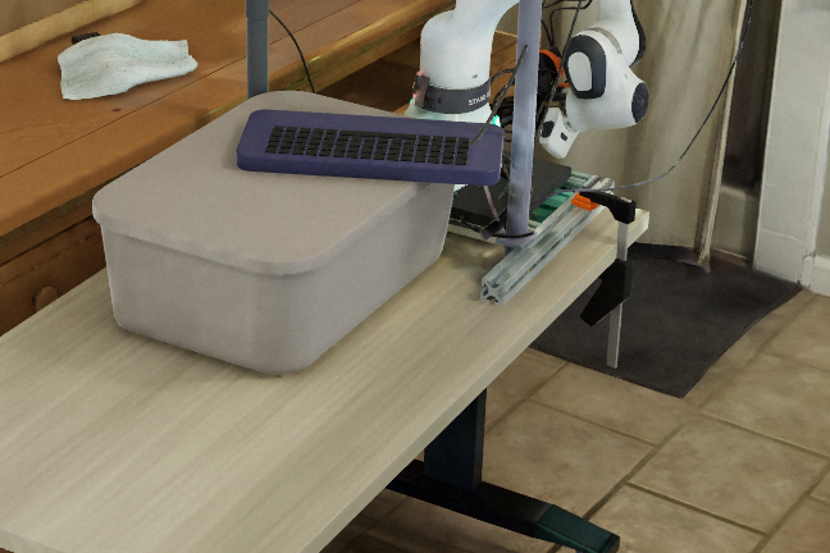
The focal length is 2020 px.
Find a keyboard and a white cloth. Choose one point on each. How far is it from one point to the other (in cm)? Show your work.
Keyboard: pixel (390, 154), depth ≈ 286.5 cm
White cloth: pixel (127, 53), depth ≈ 329.4 cm
Offset across the image ≈ 48.8 cm
Depth offset = 329.4 - 286.5 = 42.9 cm
Total distance = √(offset across the image² + depth offset²) = √(48.8² + 42.9²) = 65.0 cm
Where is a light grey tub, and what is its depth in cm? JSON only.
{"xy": [211, 265], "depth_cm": 266.8}
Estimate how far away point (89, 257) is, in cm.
309.3
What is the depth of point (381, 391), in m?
2.708
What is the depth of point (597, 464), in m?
3.924
